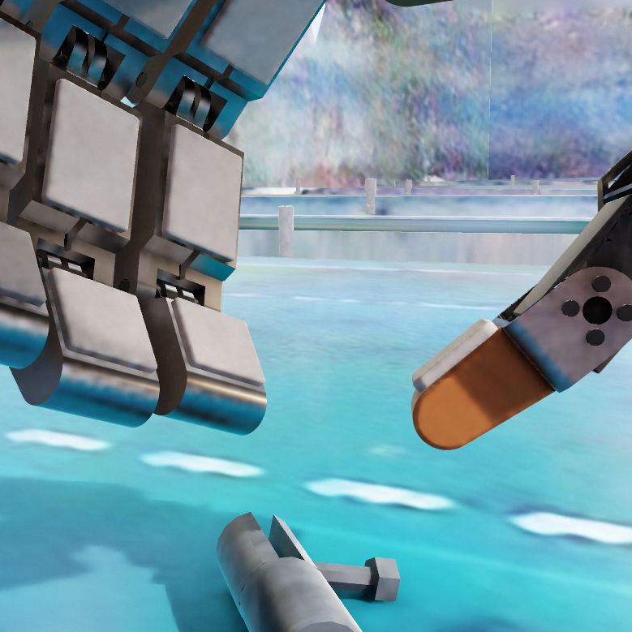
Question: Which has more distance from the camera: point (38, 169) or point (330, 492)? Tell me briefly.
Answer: Point (330, 492) is more distant.

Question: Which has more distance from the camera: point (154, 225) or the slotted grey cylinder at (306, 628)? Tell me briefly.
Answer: Point (154, 225) is more distant.

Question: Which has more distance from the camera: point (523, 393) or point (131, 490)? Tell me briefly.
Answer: Point (131, 490) is more distant.

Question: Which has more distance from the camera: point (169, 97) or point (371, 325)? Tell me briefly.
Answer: Point (371, 325) is more distant.

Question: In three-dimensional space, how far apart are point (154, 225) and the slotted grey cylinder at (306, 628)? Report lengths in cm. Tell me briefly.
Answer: Close to 11.2 cm.

